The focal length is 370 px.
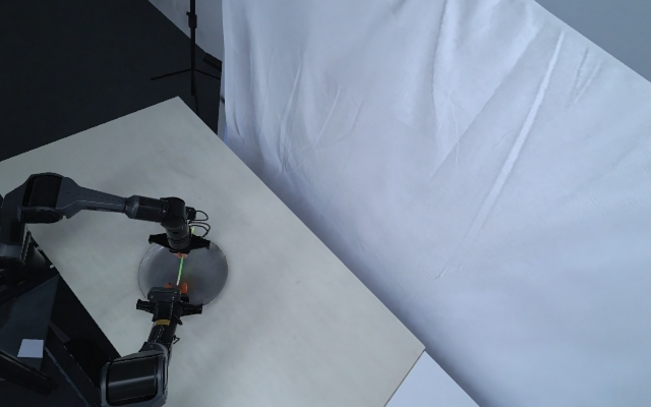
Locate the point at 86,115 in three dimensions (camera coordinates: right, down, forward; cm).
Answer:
(-146.8, -54.2, 228.1)

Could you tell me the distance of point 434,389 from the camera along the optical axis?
3.869 ft

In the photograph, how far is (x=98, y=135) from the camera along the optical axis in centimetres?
135.7

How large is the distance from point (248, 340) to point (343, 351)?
30.0 cm

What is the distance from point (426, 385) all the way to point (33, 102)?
261.1cm

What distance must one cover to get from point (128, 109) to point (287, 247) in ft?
5.708

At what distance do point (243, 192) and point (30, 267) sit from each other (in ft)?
2.181

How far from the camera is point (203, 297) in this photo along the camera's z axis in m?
1.146

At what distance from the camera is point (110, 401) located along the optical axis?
2.014 ft

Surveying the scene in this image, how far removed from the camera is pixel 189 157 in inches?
55.84

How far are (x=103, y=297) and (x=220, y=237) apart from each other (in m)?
0.379

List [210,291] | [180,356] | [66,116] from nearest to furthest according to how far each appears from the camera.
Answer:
[180,356]
[210,291]
[66,116]

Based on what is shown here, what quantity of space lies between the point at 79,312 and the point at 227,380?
1064 mm

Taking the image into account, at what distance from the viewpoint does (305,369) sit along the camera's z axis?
3.661 ft

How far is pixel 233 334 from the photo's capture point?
1.113m

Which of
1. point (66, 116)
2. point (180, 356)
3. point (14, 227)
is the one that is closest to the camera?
point (14, 227)

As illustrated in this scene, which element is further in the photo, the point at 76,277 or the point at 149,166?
the point at 149,166

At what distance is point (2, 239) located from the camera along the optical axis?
871 mm

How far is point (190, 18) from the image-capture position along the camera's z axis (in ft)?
7.048

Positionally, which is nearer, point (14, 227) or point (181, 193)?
point (14, 227)

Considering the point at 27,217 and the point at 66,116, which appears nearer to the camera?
the point at 27,217

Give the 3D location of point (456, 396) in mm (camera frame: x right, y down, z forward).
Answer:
(418, 617, 1186)

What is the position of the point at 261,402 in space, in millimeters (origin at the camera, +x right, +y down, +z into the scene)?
(-178, 556, 1036)
